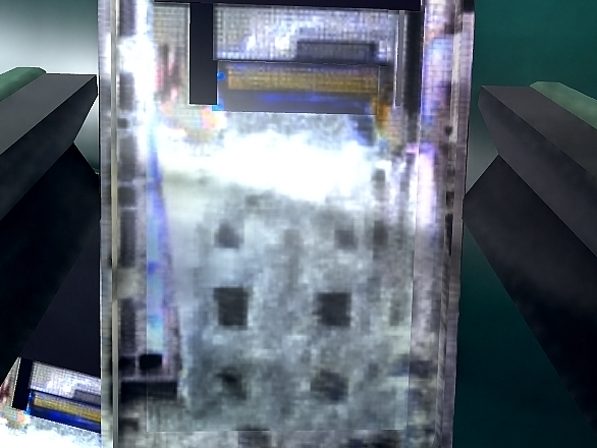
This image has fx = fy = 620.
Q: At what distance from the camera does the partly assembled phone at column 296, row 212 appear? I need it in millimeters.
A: 100 mm
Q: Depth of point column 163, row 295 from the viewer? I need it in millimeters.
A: 100 mm
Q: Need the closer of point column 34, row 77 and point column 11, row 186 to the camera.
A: point column 11, row 186
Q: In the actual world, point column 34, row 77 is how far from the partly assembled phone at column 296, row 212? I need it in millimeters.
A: 44 mm
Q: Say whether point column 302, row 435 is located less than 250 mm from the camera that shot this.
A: yep
